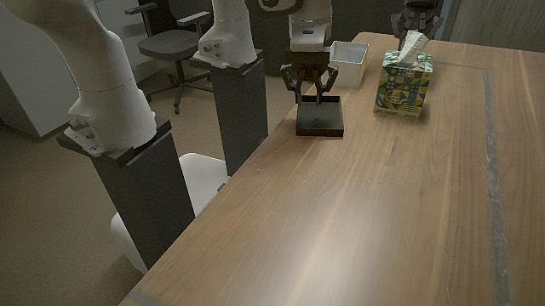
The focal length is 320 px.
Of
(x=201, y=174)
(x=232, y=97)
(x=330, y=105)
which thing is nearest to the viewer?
(x=330, y=105)

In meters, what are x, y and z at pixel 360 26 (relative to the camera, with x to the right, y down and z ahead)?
(0.666, -0.955, 2.395)

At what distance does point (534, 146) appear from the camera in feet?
2.277

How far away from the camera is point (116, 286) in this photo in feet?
4.655

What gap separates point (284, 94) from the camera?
2.745 meters

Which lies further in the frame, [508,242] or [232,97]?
[232,97]

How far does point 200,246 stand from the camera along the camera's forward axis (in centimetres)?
52.4

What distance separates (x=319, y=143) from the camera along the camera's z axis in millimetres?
733

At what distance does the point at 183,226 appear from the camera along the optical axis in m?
0.950

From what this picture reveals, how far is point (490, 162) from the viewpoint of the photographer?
658mm

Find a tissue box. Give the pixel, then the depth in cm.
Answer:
(403, 101), 77.8 cm

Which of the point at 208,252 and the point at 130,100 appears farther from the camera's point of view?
the point at 130,100

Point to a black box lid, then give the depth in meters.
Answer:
(324, 124), 0.787 meters

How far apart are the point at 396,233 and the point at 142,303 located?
1.340ft

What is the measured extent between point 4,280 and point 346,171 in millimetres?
1700

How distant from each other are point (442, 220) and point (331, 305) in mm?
255

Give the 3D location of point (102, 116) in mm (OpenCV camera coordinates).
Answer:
(-353, -75, 659)

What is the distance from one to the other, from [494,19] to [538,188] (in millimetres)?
1943

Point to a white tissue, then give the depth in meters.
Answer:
(413,50), 0.719 meters

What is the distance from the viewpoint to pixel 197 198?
1.306m
